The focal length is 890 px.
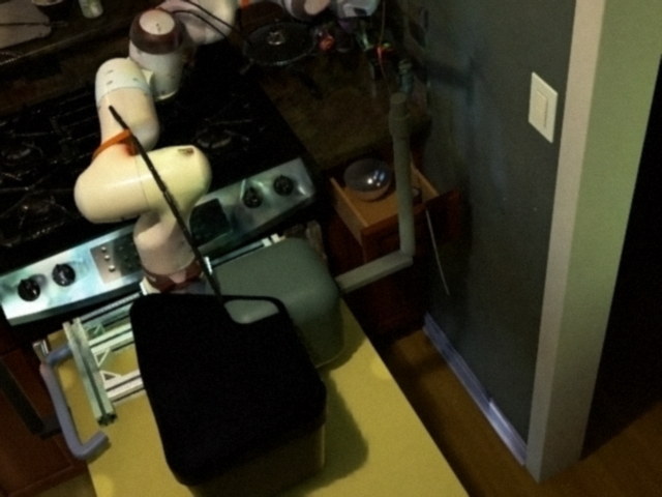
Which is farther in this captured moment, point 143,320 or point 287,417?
point 143,320

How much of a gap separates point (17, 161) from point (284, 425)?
3.751 feet

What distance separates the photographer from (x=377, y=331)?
8.838 ft

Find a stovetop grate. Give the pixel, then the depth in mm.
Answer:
[64,157], 2149 mm

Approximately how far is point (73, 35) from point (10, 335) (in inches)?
30.28

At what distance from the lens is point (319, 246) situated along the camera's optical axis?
79.95 inches

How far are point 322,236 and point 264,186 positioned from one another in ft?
0.92

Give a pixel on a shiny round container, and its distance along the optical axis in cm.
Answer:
(369, 172), 227.8 cm

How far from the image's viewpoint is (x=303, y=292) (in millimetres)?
1645

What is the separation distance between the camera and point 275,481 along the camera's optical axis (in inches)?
62.84

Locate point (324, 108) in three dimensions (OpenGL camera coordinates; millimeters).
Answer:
(-17, 349, -2217)

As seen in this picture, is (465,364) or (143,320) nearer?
(143,320)

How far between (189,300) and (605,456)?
1416 mm

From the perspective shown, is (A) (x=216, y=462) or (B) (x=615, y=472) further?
(B) (x=615, y=472)

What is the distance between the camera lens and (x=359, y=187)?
2.27 meters

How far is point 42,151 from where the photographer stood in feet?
7.26

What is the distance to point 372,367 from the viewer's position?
1800mm

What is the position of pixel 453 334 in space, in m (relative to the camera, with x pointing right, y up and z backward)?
(0.368, -0.259, -2.675)

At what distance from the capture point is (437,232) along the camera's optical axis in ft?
6.95
